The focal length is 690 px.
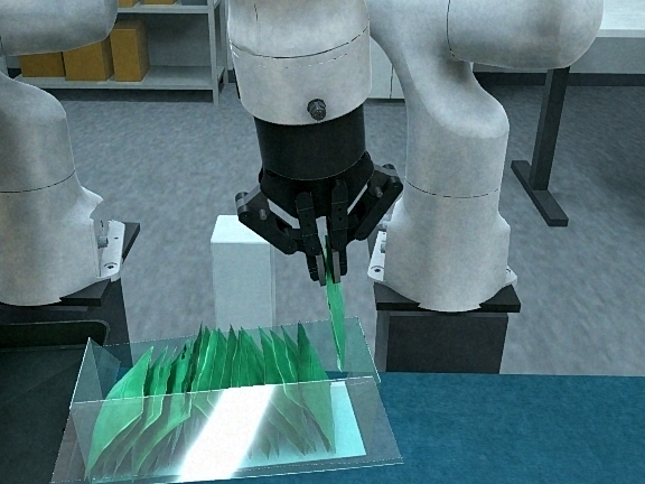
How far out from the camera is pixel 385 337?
0.859 meters

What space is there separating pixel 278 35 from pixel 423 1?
346 millimetres

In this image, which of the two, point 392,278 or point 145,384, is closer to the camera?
point 145,384

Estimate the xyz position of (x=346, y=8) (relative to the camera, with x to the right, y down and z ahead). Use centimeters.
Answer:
(1.4, -13.4, 39.7)

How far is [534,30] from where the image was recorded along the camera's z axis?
64.2cm

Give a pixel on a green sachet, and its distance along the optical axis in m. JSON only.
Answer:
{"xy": [339, 331], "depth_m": 0.556}

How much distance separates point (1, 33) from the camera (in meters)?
0.687

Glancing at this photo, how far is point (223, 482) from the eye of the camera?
58.6cm

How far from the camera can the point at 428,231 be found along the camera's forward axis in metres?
0.791

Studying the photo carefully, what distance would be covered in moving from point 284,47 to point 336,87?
0.042 metres

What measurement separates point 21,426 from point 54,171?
11.29 inches

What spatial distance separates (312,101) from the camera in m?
0.416

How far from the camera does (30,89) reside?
2.491 feet

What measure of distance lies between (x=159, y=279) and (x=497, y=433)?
1.752m

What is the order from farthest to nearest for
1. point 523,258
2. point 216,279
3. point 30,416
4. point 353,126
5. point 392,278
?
point 523,258 → point 216,279 → point 392,278 → point 30,416 → point 353,126

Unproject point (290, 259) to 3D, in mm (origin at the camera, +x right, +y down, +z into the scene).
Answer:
(-111, 60, 2384)

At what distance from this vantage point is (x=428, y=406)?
676 millimetres

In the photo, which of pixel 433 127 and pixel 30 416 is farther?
pixel 433 127
